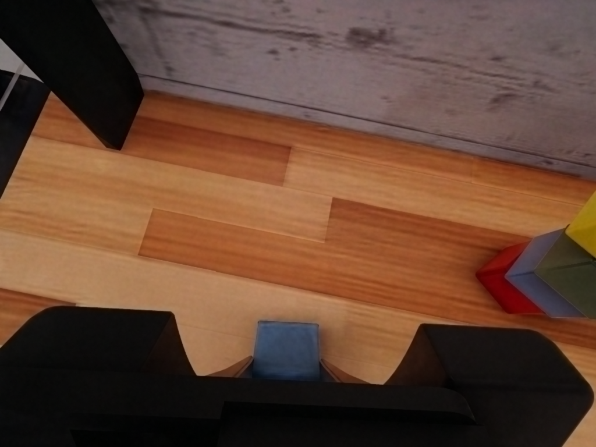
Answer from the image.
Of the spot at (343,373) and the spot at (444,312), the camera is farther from the spot at (444,312).
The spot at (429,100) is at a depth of 18.0 cm.
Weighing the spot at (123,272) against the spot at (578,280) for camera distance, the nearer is the spot at (578,280).
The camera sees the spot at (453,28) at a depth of 13.7 cm.
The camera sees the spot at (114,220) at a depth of 20.0 cm.
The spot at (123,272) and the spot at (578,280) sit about 21.4 cm from each other.
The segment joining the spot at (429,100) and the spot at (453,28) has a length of 4.6 cm.
